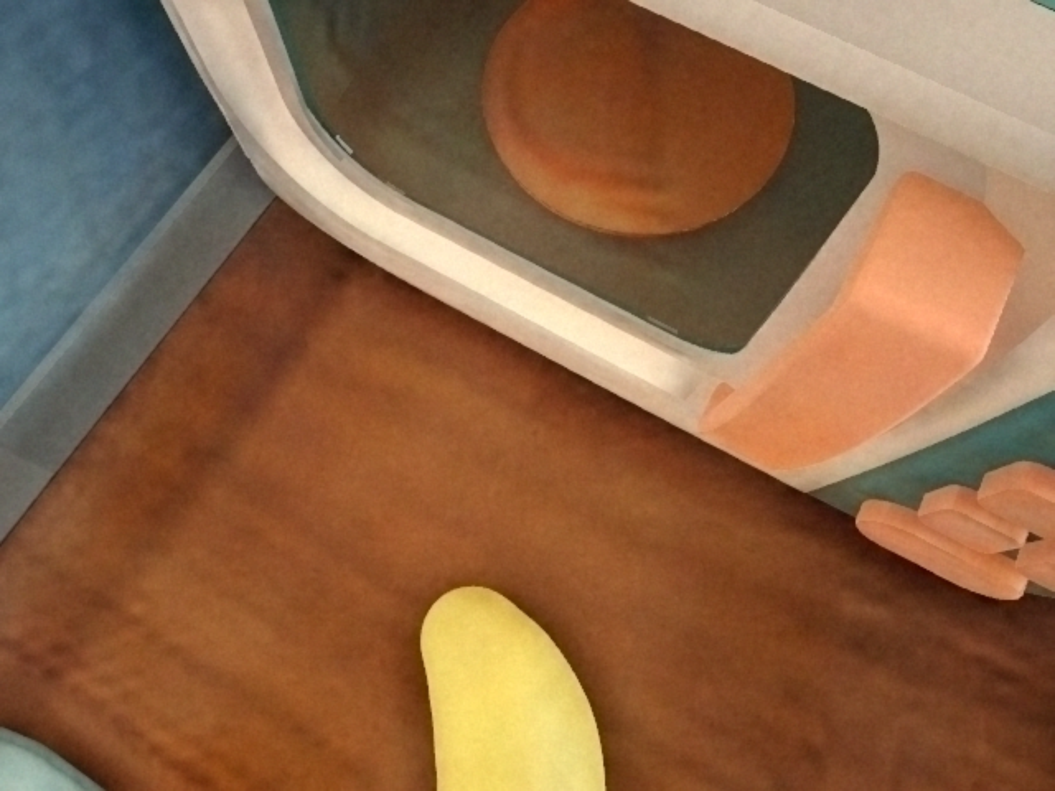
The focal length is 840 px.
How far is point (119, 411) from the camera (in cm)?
22.0
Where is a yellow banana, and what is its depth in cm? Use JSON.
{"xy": [475, 673], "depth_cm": 17.8}
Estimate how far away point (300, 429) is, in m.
0.219
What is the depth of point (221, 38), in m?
0.158
